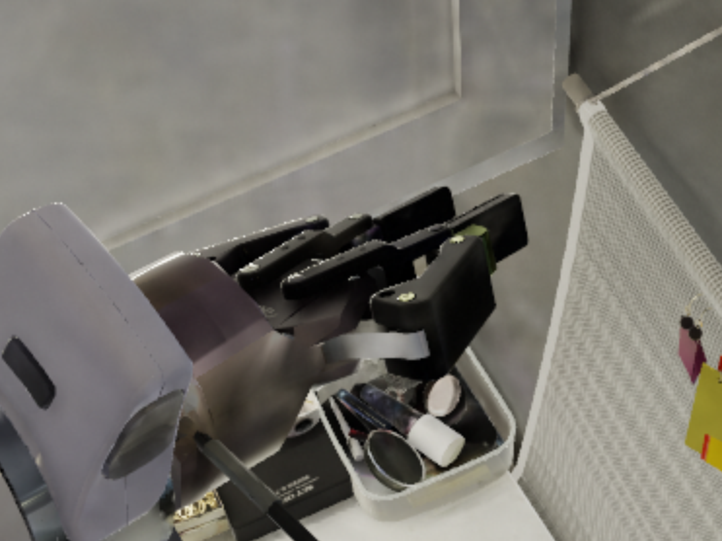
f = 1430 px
Operator: camera to the white cylinder at 429,427 distance pls
In cm, please. Round it.
Robot: Around 124 cm
Operator: Which is nearer to us in this shot, the jewellery trays at 209,518 or point 541,230?
Robot: Point 541,230
Operator: I want to know how far the round compact at 394,448 is from the jewellery trays at 209,518. In cm, please. Round it.
Robot: Around 17 cm
